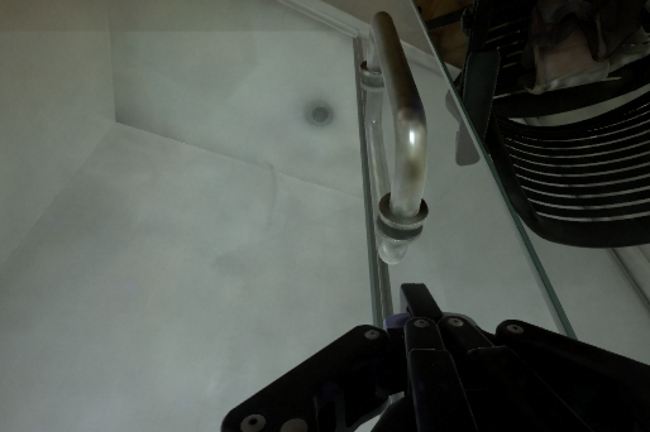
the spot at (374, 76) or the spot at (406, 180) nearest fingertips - The spot at (406, 180)
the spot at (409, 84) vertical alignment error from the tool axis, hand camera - Up by 11.1 cm
